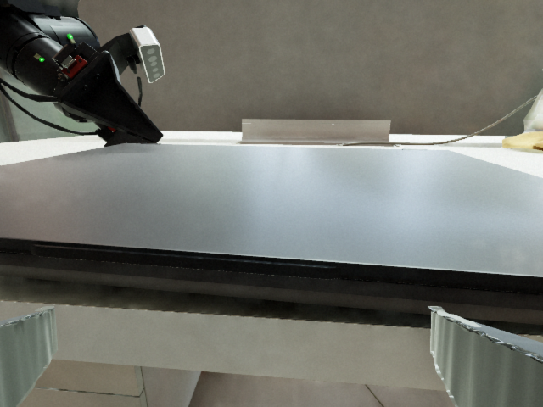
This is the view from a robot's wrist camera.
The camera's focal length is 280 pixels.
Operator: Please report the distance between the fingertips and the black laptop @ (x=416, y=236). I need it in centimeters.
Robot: Looks like 6.2 centimeters.
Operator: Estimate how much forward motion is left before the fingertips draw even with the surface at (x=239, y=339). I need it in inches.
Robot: Approximately 1.1 inches.
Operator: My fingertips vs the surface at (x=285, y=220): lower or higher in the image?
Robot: In the image, the fingertips appear lower than the surface at (x=285, y=220).
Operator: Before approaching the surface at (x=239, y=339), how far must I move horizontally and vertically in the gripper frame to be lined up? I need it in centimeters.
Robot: The alignment correction needed for the surface at (x=239, y=339) in the end effector's frame is 0.4 centimeters to the left and 1.6 centimeters down.
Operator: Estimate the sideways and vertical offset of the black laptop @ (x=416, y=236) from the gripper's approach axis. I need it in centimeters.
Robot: Go 5.2 centimeters to the right and 1.9 centimeters up.
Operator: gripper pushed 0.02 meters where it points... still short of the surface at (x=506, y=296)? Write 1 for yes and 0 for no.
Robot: 0
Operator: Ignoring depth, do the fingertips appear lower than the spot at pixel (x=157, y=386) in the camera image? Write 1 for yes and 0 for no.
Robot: 0.
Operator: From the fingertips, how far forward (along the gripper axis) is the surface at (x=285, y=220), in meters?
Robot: 0.039 meters forward.
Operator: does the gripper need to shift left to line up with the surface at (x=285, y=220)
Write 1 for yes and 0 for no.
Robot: 0
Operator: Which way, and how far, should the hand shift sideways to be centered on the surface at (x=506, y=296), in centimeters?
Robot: From here, 6.7 centimeters to the right.
